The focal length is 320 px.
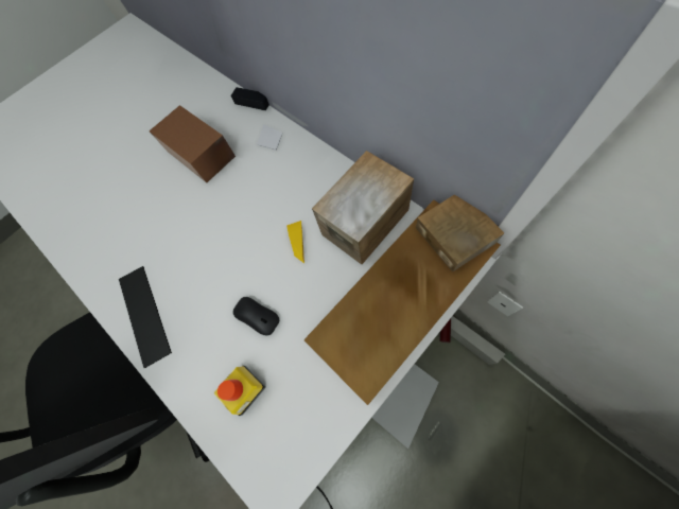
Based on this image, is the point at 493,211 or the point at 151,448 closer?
the point at 493,211

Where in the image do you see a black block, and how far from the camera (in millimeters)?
[258,101], 1017 millimeters

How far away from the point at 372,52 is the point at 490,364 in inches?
47.54

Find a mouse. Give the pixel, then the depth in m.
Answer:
(246,304), 0.775 m

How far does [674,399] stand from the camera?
736 mm

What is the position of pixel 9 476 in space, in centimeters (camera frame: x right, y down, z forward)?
(-44.5, 29.9, 43.7)

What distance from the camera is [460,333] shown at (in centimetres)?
128.3

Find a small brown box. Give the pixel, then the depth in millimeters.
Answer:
(440, 224), 688 millimeters

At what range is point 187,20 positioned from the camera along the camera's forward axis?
1012mm

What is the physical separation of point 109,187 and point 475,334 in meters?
1.374

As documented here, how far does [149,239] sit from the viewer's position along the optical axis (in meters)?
0.912

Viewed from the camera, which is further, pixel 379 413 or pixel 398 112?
pixel 379 413

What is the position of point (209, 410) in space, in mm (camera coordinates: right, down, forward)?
(-289, 348, 722)

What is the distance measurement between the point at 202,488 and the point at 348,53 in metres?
1.554

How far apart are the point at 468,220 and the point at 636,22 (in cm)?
40.4

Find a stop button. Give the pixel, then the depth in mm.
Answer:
(247,384), 678 mm

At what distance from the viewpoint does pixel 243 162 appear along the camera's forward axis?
976 millimetres

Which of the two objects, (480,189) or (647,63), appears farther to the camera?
(480,189)

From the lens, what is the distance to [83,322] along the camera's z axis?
3.506ft

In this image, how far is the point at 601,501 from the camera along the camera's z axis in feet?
3.674

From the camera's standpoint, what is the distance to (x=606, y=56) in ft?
1.129
